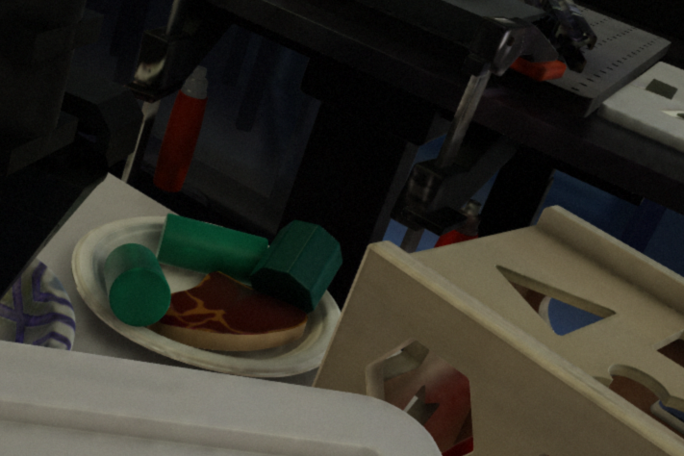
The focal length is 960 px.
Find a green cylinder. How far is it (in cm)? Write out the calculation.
Pixel: (139, 289)
Edges: (108, 297), (163, 272)
Apparent size = √((163 − 108)² + (297 − 272)²) = 60 px
Actual size ≈ 2.9 cm
Depth = focal length × actual size ÷ apparent size = 960 × 2.9 ÷ 60 = 46.4 cm
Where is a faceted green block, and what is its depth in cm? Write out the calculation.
Pixel: (312, 261)
Edges: (278, 299), (321, 226)
Apparent size = √((321 − 278)² + (299 − 226)²) = 85 px
Actual size ≈ 4.7 cm
Depth = focal length × actual size ÷ apparent size = 960 × 4.7 ÷ 85 = 53.1 cm
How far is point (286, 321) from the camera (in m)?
0.51
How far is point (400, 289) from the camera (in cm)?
31.5
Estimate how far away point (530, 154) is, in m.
0.63
